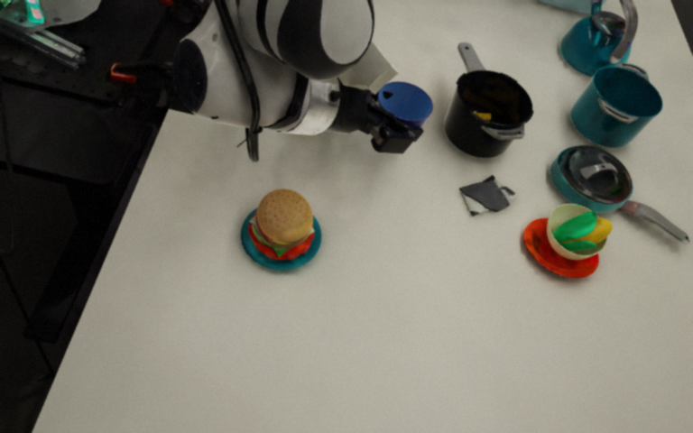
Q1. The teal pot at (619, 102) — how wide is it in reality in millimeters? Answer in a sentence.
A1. My estimate is 143 millimetres.

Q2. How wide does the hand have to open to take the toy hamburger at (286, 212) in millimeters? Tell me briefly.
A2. Probably around 65 millimetres.

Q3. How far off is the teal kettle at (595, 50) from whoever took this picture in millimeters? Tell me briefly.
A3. Maybe 1019 millimetres.

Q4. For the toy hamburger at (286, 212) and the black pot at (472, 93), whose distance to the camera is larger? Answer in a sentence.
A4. The black pot is more distant.

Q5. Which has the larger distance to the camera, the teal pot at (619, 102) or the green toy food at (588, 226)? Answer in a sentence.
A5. The teal pot lies farther out.

